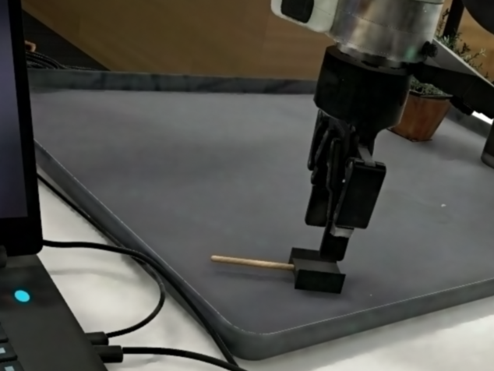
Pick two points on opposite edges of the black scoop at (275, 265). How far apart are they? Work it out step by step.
Real span ≈ 12.0 cm
Endpoints: (211, 257), (345, 274)
Span in the image = √((345 - 211)² + (274 - 257)²) = 135 px
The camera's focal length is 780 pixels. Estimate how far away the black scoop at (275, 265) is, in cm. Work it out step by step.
Depth = focal length × real span / span in the image = 780 × 12.0 / 135 = 69.3 cm
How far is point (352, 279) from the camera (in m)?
0.741
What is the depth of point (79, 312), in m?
0.586
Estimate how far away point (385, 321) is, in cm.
67.3
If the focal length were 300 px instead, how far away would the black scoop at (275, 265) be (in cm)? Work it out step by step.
Depth = focal length × real span / span in the image = 300 × 12.0 / 135 = 26.7 cm
